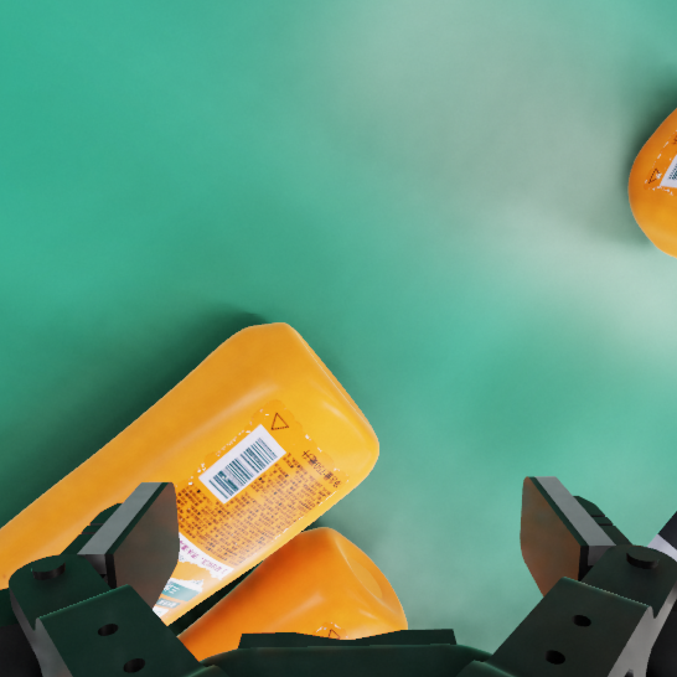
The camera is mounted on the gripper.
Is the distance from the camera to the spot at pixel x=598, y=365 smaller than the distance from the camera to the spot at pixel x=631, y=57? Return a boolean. false
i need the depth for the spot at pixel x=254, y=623 The distance from the camera to the spot at pixel x=254, y=623 is 29.1 cm.
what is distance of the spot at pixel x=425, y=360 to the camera From the viewpoint of this photo, the spot at pixel x=425, y=360 is 32.6 cm away.
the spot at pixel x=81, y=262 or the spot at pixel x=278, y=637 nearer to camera Looking at the spot at pixel x=81, y=262 and the spot at pixel x=278, y=637, the camera sits closer to the spot at pixel x=278, y=637.
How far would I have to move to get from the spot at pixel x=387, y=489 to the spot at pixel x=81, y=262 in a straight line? Measured in 3D, the distance from the spot at pixel x=387, y=489 to the spot at pixel x=81, y=262 is 20.8 cm.
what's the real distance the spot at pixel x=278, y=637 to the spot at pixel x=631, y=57 The distance of the spot at pixel x=278, y=637 from the spot at pixel x=631, y=57 is about 32.1 cm.
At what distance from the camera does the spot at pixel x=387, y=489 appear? Seen from the camera, the spot at pixel x=387, y=489 lies at a depth of 35.2 cm.
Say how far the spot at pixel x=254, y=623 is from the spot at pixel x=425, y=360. The estimated distance from the spot at pixel x=425, y=360 to the spot at pixel x=254, y=623 is 16.3 cm.
